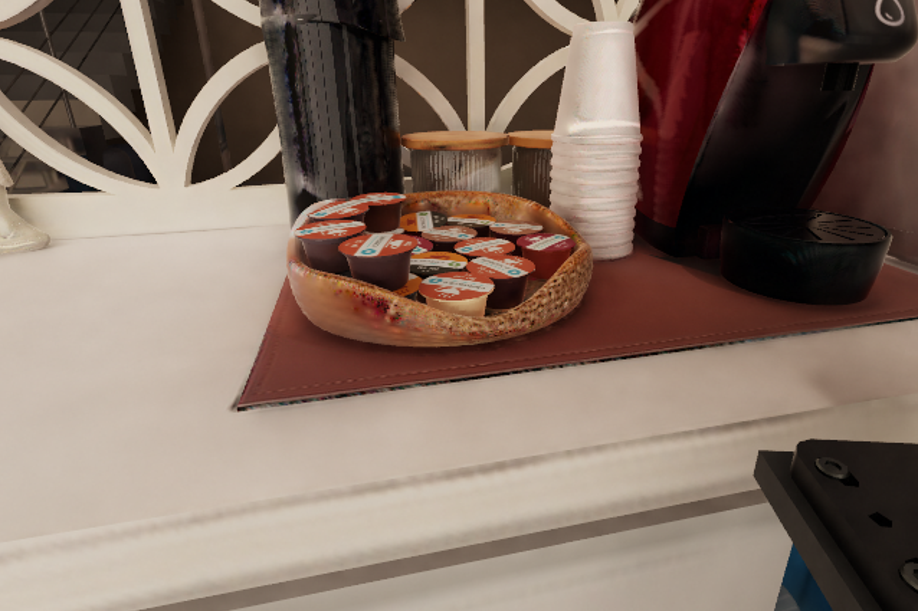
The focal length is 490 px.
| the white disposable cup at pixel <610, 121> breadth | 6 cm. |
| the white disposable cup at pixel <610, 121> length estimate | 9 cm. |
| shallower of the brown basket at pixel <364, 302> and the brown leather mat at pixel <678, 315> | The brown basket. |
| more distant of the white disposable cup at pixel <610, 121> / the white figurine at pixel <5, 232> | The white figurine. |
